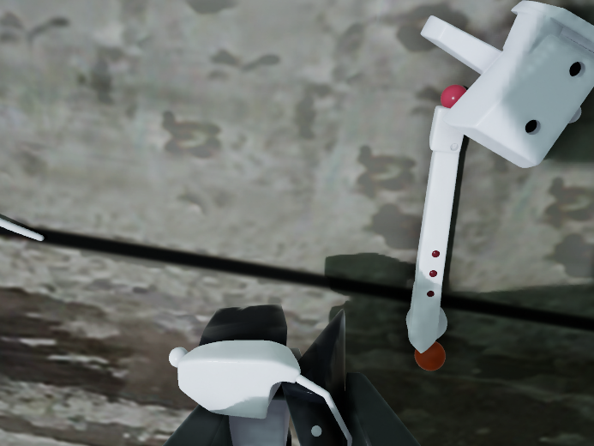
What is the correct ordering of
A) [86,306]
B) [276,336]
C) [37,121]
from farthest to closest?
[86,306], [37,121], [276,336]

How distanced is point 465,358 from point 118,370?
0.10 m

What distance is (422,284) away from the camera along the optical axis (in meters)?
0.14

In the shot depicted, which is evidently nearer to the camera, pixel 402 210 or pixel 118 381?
pixel 402 210

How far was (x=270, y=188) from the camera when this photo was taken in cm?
14.2

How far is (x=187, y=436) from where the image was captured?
8.6cm

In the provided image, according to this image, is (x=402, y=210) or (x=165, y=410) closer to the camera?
(x=402, y=210)

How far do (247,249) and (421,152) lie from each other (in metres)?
0.05

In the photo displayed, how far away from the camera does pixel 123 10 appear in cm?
12.5

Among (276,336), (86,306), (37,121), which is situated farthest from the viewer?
(86,306)

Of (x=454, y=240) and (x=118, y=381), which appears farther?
(x=118, y=381)

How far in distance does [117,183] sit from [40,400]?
0.07 m

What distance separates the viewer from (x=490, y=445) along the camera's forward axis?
175 mm

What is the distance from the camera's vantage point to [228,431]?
102 millimetres

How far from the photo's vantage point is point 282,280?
0.15m

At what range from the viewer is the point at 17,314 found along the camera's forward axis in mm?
159

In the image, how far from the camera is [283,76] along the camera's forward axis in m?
0.13

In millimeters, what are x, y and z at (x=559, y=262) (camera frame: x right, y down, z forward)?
(64, 10, 149)

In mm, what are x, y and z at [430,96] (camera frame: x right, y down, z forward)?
(29, -28, 131)

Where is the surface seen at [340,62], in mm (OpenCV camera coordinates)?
(9, -35, 129)

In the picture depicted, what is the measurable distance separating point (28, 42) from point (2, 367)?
0.09 meters

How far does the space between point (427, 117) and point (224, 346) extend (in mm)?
72

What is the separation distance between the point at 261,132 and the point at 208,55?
0.80 inches
